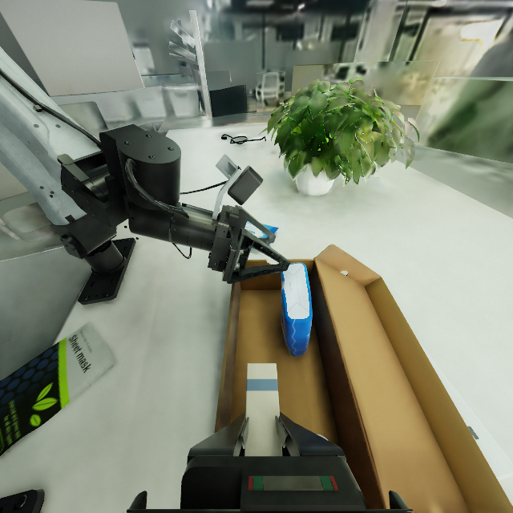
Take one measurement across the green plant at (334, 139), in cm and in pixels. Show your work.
True size ≈ 36.9 cm
Opposite edges: (288, 172), (391, 101)
Size in pixels = √((391 − 288)² + (172 − 101)²) = 125 px
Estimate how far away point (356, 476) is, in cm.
20.7
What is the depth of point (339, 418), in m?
0.251
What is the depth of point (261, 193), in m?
0.742
